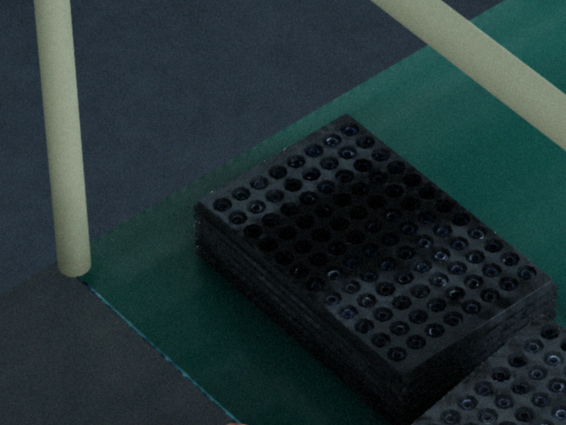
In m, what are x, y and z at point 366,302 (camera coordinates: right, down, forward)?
(0.067, 0.071, 2.787)

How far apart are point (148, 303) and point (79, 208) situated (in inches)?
3.94

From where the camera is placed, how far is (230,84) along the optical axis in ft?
13.64

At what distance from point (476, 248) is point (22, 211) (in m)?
1.28

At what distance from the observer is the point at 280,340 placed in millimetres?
2837

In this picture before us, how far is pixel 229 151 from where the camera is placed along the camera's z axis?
4076 millimetres

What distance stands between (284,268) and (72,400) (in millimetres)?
201

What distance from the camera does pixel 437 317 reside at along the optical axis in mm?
2767

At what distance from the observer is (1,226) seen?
4.00 metres

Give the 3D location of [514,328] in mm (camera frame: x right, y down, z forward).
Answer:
(185, 93, 2794)

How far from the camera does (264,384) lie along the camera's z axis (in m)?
2.80

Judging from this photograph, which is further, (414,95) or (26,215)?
(26,215)

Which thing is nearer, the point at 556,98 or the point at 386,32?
the point at 556,98

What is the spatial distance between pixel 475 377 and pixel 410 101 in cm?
43.2

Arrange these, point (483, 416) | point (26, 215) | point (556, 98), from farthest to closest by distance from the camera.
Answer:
point (26, 215), point (483, 416), point (556, 98)

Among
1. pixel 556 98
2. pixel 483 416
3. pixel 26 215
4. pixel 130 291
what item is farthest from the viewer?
pixel 26 215

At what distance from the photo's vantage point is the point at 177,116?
162.21 inches

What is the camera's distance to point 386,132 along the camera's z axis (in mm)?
3008

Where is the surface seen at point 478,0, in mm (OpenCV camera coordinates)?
(239, -258, 4256)

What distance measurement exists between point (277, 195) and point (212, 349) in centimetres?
14.1

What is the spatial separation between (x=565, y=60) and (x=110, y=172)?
42.79 inches

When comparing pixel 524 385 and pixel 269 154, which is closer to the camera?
pixel 524 385

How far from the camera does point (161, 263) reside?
2.90 metres
